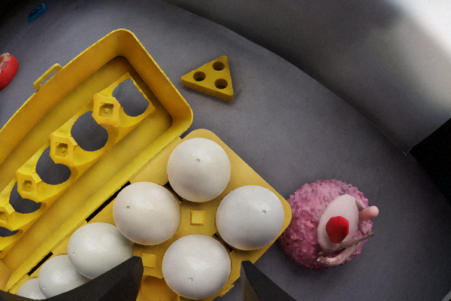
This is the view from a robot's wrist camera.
Measured from the fingertips, the yellow triangle block at (206,70) is sixteen centimetres away.
Measured from the fingertips, the white egg at (260,212) is five centimetres away.
Measured from the fingertips, the pink bumpy toy at (320,225) is eight centimetres away.
Measured from the fingertips, the point at (367,246) is sixteen centimetres away.
Measured from the fingertips, the point at (254,113) is fourteen centimetres away.
Measured from the fingertips, the point at (308,202) is eight centimetres away.
